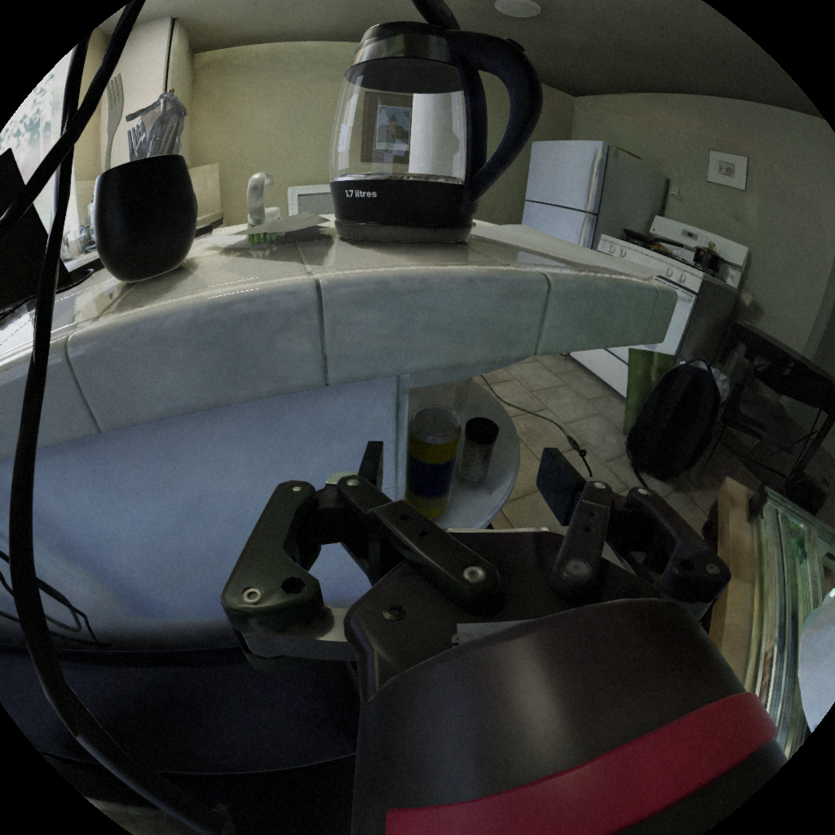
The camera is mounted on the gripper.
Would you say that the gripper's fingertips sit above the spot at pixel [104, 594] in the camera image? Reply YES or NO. YES
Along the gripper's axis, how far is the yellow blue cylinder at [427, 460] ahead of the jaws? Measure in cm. 17.6
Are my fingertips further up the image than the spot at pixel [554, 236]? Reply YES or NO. NO
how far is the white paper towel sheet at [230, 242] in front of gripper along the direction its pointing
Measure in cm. 21.6
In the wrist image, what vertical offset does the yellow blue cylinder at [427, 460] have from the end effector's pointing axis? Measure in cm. down by 9.0
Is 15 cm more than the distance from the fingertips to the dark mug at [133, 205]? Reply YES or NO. NO
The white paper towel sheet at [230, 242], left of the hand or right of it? left
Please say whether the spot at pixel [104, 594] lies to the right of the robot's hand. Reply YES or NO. NO
